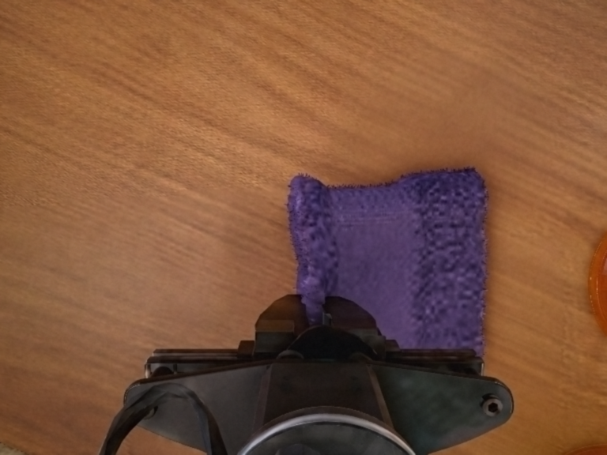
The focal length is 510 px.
* **the purple folded towel at (414, 275) range from camera:** 23 centimetres
* **the spot at pixel (218, 276) depth from viewpoint:** 26 centimetres
* **the spot at pixel (276, 163) to the purple folded towel at (414, 275) straight line:** 8 centimetres
* **measured depth of the spot at pixel (379, 133):** 25 centimetres
